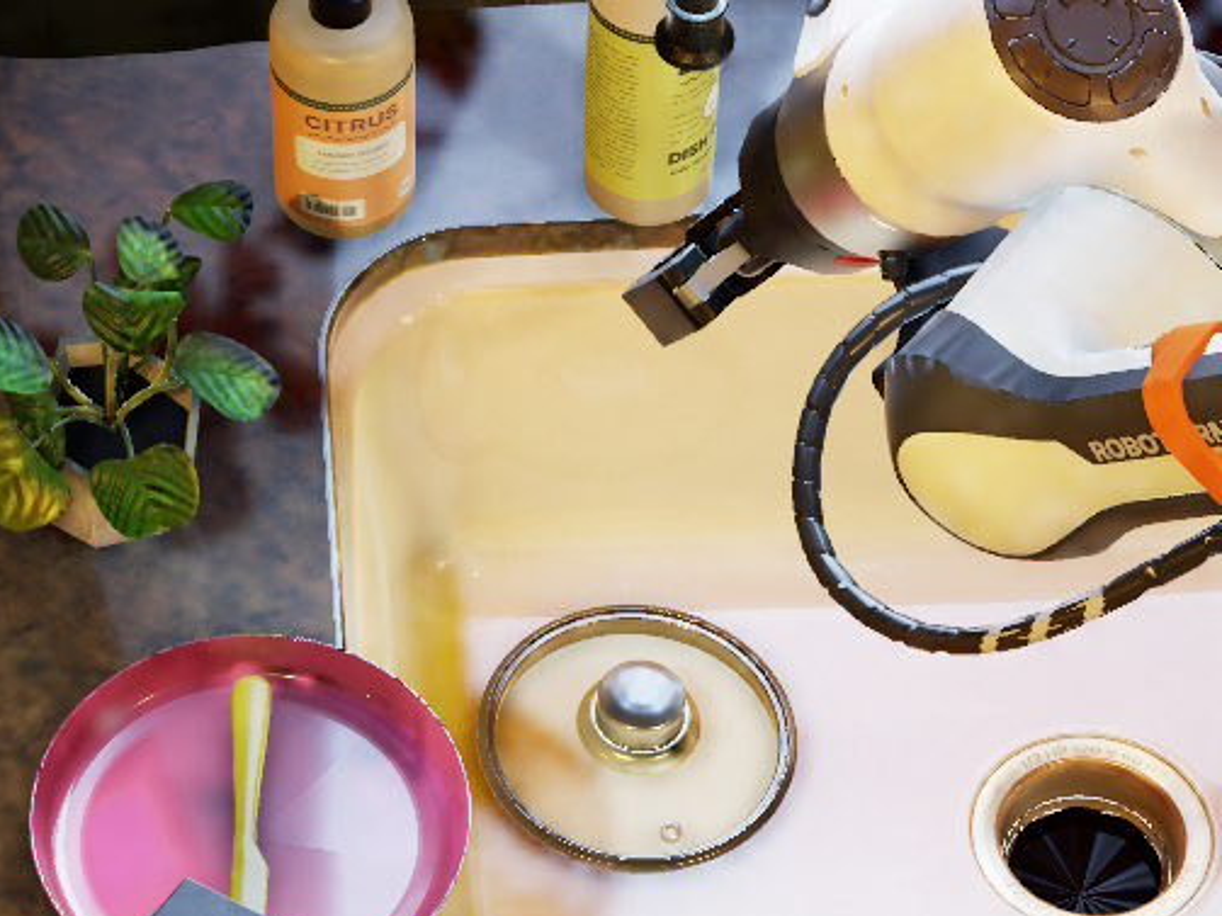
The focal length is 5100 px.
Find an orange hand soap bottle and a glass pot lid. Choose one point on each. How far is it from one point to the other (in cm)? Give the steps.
Orange hand soap bottle: at (331, 154), depth ≈ 233.4 cm
Glass pot lid: at (713, 756), depth ≈ 244.7 cm
Gap in the image plane ≈ 33.6 cm
Depth gap = 244.7 − 233.4 = 11.3 cm
Distance = √(gap in the image plane² + depth gap²) = √(33.6² + 11.3²) = 35.4 cm
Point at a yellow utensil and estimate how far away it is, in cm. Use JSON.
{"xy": [249, 688], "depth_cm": 221.9}
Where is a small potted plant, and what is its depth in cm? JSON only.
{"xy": [142, 472], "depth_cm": 219.6}
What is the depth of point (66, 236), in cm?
220.5
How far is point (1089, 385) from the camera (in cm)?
171.4
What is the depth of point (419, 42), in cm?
246.3
